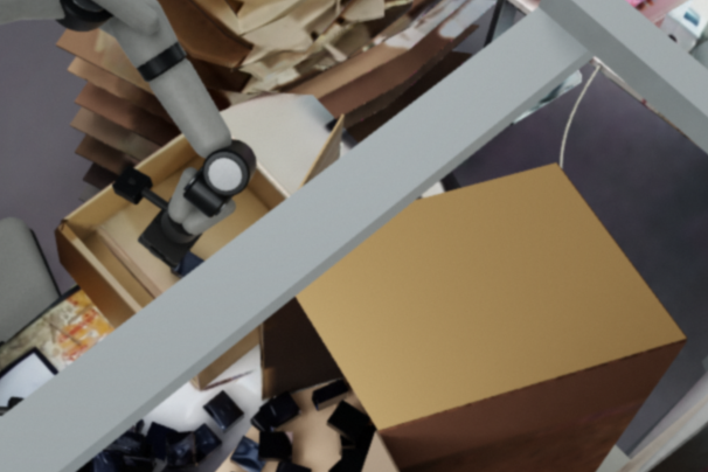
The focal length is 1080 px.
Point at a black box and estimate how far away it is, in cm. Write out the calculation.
Location: (275, 439)
Endpoints: (258, 445), (291, 447)
Span in pixels = √((291 - 258)² + (447 - 445)²) = 33 px
True span ≈ 5.1 cm
Depth = focal length · true span / span in pixels = 1080 · 5.1 / 33 = 166.9 cm
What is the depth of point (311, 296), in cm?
117.4
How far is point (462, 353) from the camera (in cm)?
115.8
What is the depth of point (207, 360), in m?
0.819
